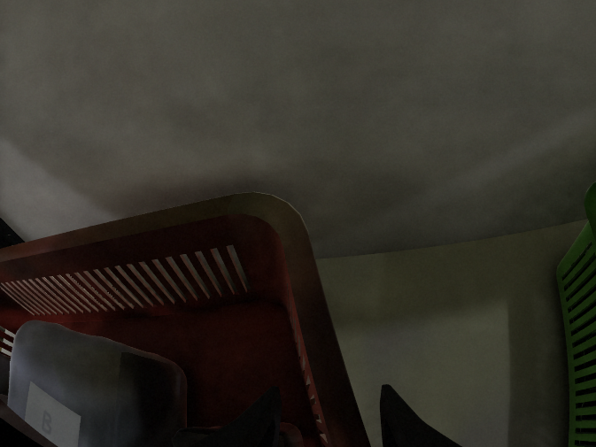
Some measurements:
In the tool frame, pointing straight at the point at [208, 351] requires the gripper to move down.
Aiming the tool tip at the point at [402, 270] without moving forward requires 0.05m right and 0.00m up.
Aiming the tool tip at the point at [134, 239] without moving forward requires 0.11m left and 0.05m up.
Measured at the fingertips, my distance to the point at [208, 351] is 0.12m.
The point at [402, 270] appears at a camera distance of 0.22m.
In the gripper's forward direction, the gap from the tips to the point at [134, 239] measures 0.04m.
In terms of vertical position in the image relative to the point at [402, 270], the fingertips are further down.
